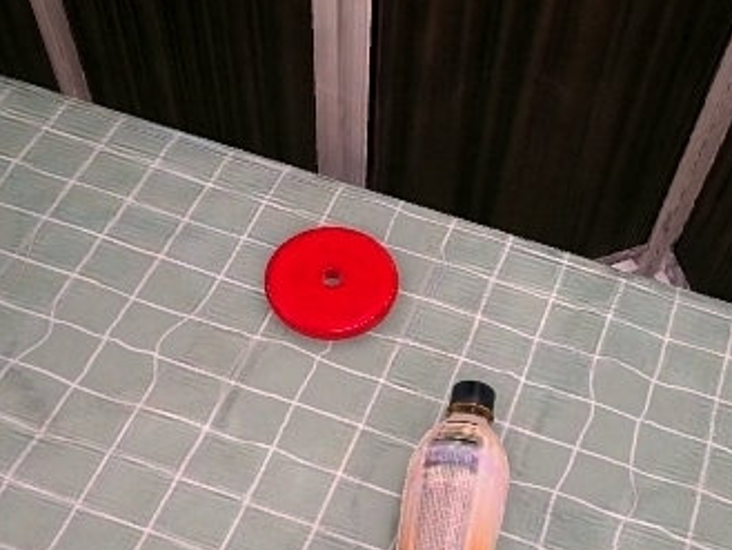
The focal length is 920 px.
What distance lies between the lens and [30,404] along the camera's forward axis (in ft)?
2.115

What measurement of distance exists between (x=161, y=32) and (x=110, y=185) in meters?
0.414

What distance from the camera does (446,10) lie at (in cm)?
87.4

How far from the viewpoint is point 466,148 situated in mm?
1045

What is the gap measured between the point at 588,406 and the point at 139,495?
30.8 centimetres

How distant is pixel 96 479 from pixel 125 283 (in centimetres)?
15.3

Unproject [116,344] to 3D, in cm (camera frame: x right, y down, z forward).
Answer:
(-17.1, 4.9, 67.3)

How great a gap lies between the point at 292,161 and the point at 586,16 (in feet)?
1.189

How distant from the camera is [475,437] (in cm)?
56.7

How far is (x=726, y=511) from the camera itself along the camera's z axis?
0.601 m

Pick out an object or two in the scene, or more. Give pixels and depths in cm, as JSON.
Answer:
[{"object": "red disc", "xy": [328, 246], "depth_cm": 71.1}]

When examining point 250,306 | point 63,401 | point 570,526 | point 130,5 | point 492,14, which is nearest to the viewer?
point 570,526

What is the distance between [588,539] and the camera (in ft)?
1.931

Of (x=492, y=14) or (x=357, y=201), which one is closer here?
(x=357, y=201)

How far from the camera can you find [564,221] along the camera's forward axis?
4.136ft

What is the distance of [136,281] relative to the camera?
0.704 meters

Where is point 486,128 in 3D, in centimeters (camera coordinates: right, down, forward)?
(13.4, -16.3, 102.9)
